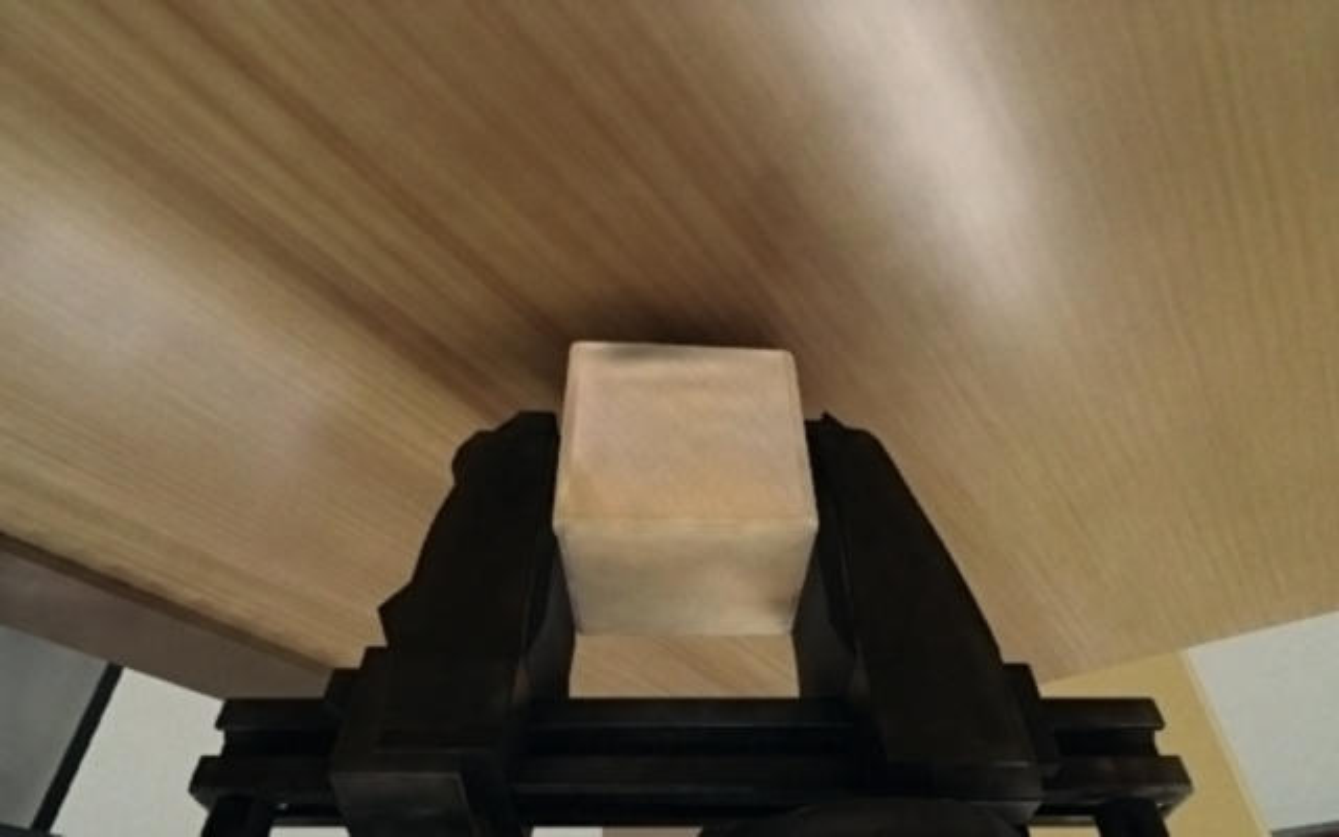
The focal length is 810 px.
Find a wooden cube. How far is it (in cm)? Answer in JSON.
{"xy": [704, 494], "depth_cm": 9.4}
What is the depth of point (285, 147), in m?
0.100
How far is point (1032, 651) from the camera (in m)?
0.209
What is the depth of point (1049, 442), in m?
0.145
